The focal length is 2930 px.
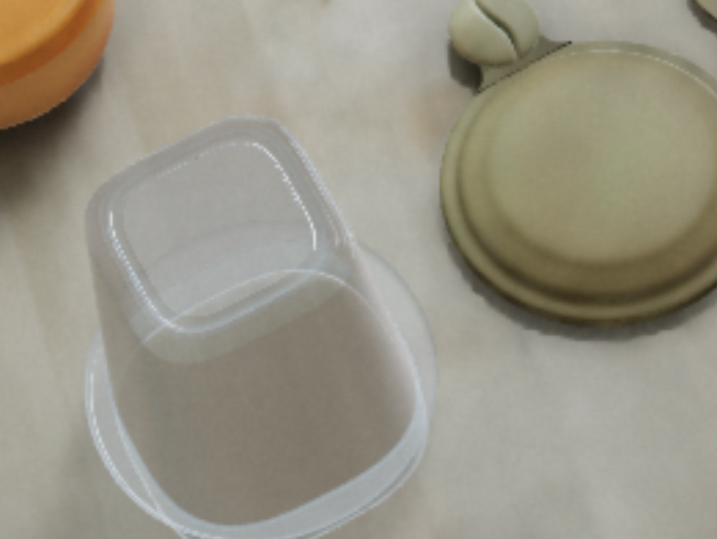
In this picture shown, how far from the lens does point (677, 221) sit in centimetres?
65.2

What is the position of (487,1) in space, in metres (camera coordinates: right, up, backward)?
(0.030, 0.063, -0.689)

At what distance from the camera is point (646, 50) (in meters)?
0.682

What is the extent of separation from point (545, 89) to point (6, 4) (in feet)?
0.408

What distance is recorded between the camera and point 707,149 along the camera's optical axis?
661mm

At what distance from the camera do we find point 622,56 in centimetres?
67.8

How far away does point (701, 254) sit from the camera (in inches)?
25.67

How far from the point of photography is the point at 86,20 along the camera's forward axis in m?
0.667

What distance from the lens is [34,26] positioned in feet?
2.169

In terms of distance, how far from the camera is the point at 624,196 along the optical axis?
0.656m

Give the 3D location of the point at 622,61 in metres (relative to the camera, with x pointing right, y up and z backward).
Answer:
(0.061, 0.048, -0.676)
